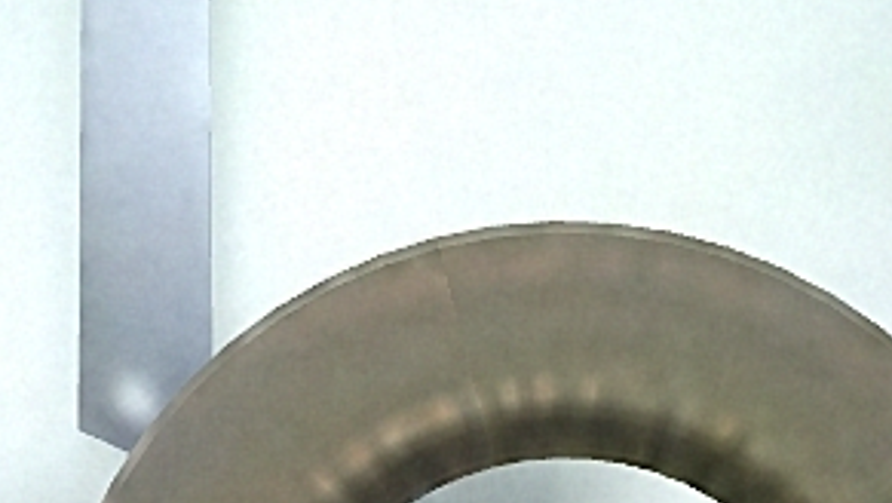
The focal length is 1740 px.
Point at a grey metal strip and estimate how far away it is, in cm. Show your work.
Pixel: (154, 280)
Endpoints: (79, 50), (210, 51)
Span in pixels = sqrt((210 - 79)^2 + (51 - 50)^2) = 131 px
Physical span ≈ 1.6 cm
Distance = focal length * physical span / span in pixels = 1740 * 1.6 / 131 = 21.3 cm
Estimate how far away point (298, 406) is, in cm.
8.9
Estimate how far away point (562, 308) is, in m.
0.089
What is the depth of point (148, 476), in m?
0.089
